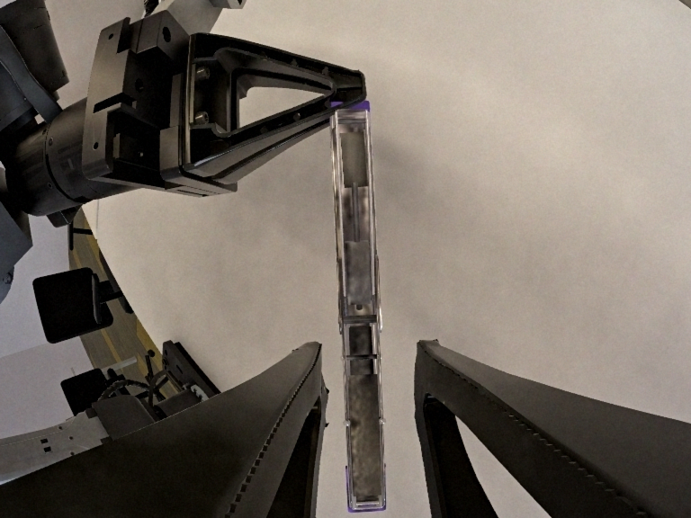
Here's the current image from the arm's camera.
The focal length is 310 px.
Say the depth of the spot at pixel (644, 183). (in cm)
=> Its depth is about 10.9 centimetres.
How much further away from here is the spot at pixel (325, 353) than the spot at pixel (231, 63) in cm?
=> Looks like 12.9 centimetres.
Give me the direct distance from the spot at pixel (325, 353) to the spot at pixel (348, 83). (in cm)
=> approx 19.4 centimetres
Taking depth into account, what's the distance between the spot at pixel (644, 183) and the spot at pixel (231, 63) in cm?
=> Straight line: 21.7 centimetres.
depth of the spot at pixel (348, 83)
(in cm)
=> Roughly 11.6 centimetres from the viewpoint.
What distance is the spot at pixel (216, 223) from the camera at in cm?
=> 28.2 centimetres.
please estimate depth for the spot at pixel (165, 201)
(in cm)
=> 33.3 centimetres.
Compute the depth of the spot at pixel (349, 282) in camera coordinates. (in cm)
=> 11.6 centimetres or so.
